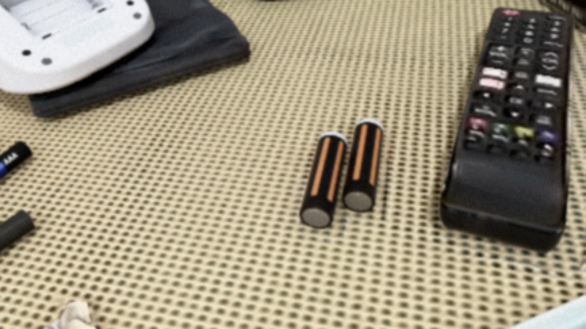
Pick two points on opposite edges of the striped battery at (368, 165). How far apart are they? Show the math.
True size ≈ 1.4 cm
Opposite edges: (347, 163), (380, 167)
Size in pixels = sqrt((380 - 347)^2 + (167 - 163)^2) = 33 px
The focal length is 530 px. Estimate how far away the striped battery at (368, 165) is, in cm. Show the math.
Distance from the camera = focal length * true size / size in pixels = 530 * 1.4 / 33 = 22.5 cm
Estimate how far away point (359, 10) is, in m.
0.38
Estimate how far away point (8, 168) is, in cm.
26.9
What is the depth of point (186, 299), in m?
0.20
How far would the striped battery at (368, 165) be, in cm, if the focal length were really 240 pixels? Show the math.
Distance from the camera = focal length * true size / size in pixels = 240 * 1.4 / 33 = 10.2 cm
